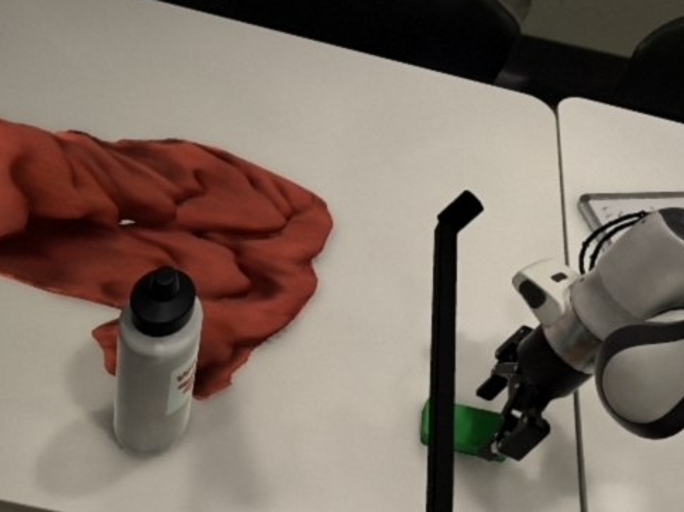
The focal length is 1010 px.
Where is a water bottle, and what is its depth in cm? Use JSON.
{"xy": [168, 374], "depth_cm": 95.8}
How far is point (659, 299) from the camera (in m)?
0.906
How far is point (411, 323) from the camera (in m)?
1.259
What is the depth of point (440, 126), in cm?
153.4
